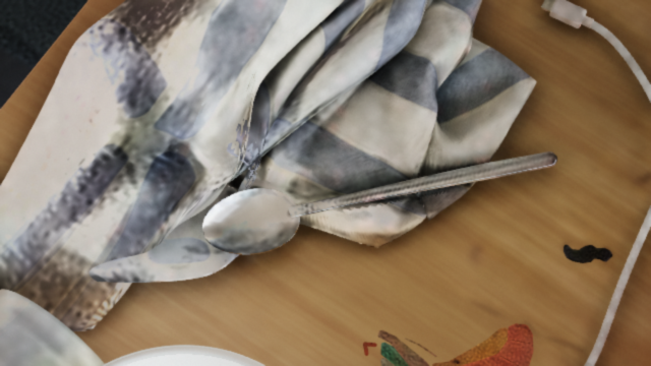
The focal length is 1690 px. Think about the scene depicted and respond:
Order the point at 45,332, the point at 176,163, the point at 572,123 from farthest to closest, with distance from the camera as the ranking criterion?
the point at 572,123 → the point at 176,163 → the point at 45,332

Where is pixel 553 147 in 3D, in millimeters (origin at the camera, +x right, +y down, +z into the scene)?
(101, -16, 746)

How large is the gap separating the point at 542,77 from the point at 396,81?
73 millimetres

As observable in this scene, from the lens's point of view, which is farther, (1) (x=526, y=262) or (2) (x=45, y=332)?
(1) (x=526, y=262)

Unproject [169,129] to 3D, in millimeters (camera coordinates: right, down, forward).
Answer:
(-65, -22, 702)

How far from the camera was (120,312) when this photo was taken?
724 mm

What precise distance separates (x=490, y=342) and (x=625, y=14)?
167 mm

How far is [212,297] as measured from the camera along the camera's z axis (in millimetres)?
726

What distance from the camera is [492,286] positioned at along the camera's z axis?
0.725m

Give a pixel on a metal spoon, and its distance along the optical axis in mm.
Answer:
[230,218], 723 mm

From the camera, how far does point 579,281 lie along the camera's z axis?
2.378 feet

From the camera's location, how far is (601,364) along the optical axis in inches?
28.03

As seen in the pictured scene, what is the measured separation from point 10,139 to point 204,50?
11.0 cm

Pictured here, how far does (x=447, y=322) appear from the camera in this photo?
0.720m

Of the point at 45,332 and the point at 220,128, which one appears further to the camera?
the point at 220,128

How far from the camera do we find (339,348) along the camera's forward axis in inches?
28.21

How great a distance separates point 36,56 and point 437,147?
695 millimetres

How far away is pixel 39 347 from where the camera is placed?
65.0 cm

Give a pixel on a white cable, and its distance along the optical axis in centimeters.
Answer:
(579,14), 76.0 centimeters
